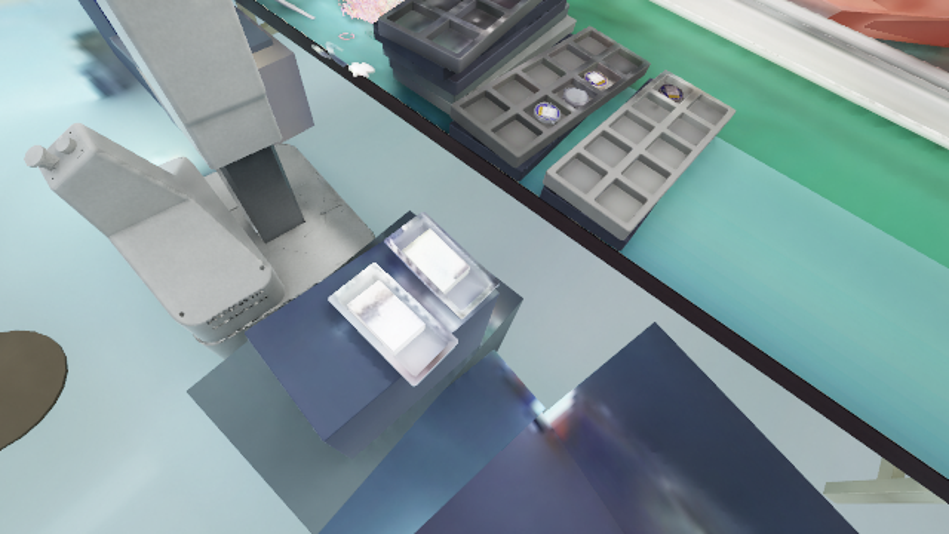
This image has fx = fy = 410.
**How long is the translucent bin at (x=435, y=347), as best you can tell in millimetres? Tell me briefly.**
Maybe 181 mm.

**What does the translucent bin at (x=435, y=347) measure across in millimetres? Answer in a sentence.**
I'd estimate 88 mm.

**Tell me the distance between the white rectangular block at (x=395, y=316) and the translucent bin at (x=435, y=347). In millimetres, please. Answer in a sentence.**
It comes to 74 mm.

